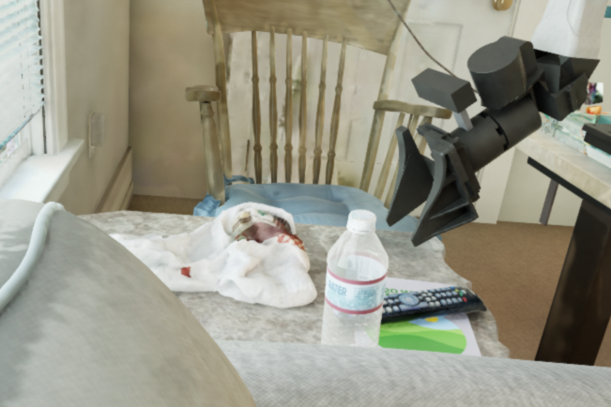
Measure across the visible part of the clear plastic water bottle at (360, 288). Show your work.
Physical size ≈ 6.2 cm
Opposite edges: (325, 286), (384, 290)
Size in pixels = √((384 - 325)² + (290 - 286)²) = 59 px
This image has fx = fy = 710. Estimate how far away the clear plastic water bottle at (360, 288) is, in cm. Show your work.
Depth = focal length · physical size / size in pixels = 710 · 6.2 / 59 = 74.6 cm
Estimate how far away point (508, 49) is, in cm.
78.7
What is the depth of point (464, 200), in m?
0.821
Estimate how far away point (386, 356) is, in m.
0.570
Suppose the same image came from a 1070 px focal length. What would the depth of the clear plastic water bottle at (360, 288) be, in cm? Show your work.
Depth = focal length · physical size / size in pixels = 1070 · 6.2 / 59 = 112.4 cm
